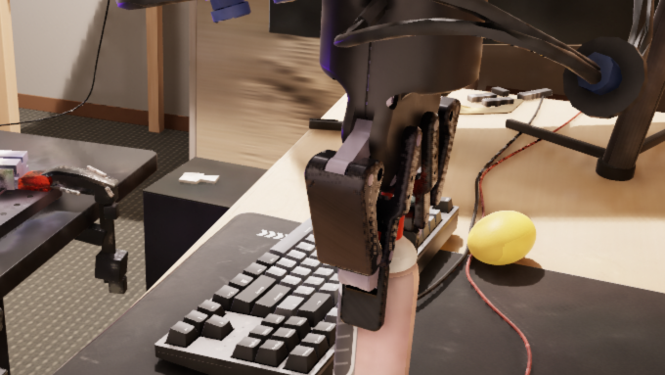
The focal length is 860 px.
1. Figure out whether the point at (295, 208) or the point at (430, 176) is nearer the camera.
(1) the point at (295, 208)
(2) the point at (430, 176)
(2)
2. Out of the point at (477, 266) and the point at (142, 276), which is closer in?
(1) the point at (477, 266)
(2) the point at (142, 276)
(1)
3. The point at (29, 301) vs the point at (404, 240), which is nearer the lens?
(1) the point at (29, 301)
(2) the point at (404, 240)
(2)
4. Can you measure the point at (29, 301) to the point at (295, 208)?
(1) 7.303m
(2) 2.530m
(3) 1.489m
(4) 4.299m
(3)
